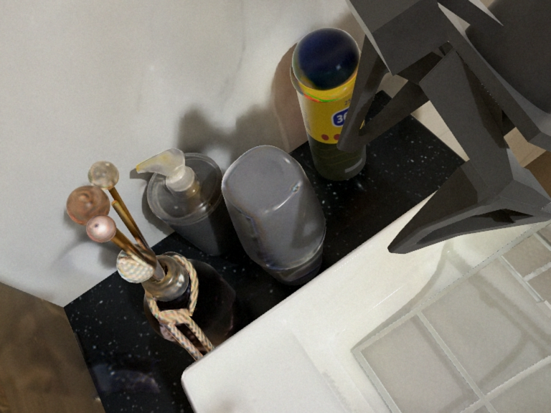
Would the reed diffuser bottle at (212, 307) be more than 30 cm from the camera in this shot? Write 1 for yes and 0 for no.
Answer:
1
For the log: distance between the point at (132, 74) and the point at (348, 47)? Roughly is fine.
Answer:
Approx. 19 cm.
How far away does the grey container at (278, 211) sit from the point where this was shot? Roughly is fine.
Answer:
Approx. 34 cm.
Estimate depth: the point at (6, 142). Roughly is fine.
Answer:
Approx. 35 cm.
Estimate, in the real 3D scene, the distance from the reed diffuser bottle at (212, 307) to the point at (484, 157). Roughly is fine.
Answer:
Approx. 28 cm.
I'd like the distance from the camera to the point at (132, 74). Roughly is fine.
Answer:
Approx. 37 cm.
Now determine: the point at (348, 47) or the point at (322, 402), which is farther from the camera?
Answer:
The point at (348, 47).
